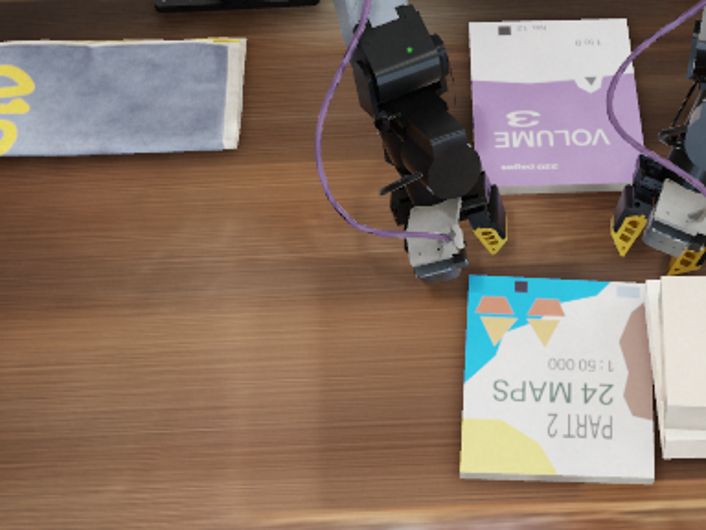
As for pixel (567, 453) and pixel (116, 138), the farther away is pixel (116, 138).
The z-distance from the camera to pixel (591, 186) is 1.87 metres.
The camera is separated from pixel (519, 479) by 1.65 metres.
